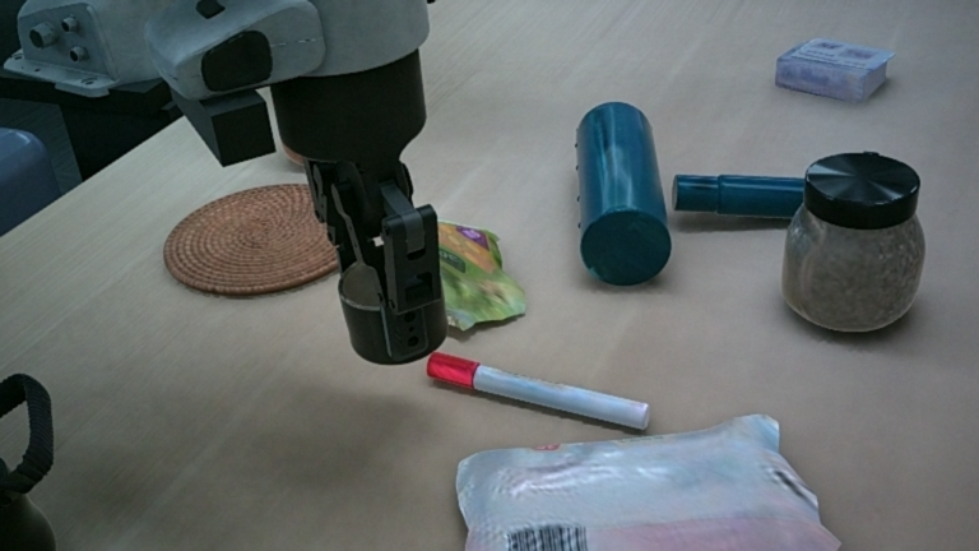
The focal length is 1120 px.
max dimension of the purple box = 98 mm
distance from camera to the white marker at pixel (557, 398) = 668 mm
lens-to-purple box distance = 1004 mm
